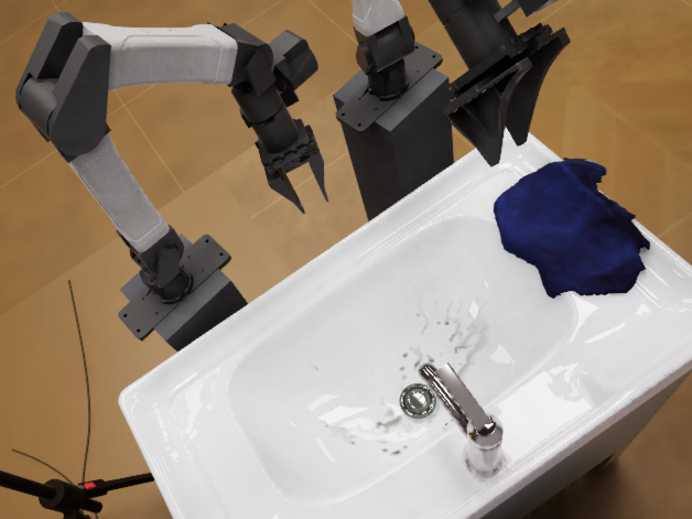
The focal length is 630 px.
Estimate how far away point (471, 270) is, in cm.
102.1
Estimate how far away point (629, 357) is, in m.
0.82
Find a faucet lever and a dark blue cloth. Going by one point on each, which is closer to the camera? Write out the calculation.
Faucet lever: pixel (479, 421), depth ≈ 68.1 cm
Dark blue cloth: pixel (565, 213), depth ≈ 91.9 cm
Compare the depths: 68.1 < 91.9
Closer: faucet lever
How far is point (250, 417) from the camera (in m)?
0.97
